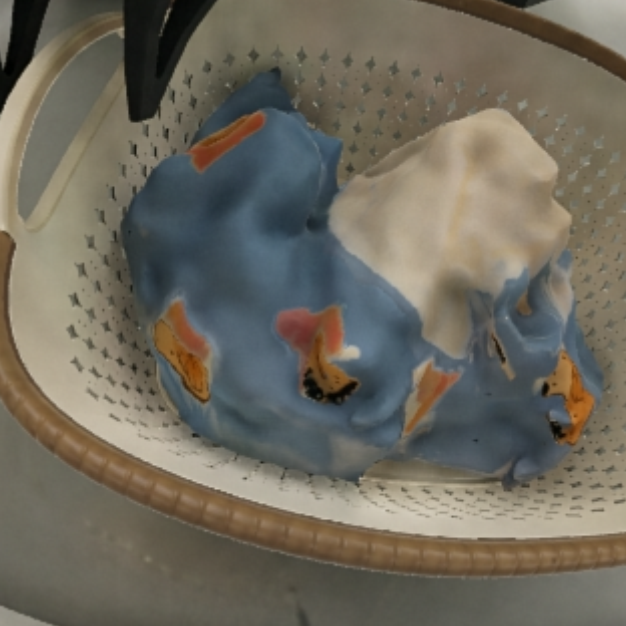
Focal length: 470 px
- camera to point (217, 227) longer than camera to point (171, 47)?
(a) No (b) Yes
- b
- Which is closest to the camera between point (398, 239) and point (77, 19)?
(a) point (77, 19) (b) point (398, 239)
- b
- depth of point (199, 558)
(a) 370 mm (b) 226 mm
- b
- Please report the distance between the lens and the blue clothes at (227, 299).
(a) 103 mm (b) 335 mm (c) 604 mm (d) 186 mm
- d
- Tell me how far into the scene point (340, 382) sits, measured from the camera.
(a) 382 mm (b) 809 mm (c) 180 mm
- c
- Point (332, 336): less than 400 mm from camera?
(a) Yes (b) No
- a
- Quick check: how far is point (77, 19) from the blue clothes at (227, 299)?
(a) 415 mm (b) 606 mm
- a
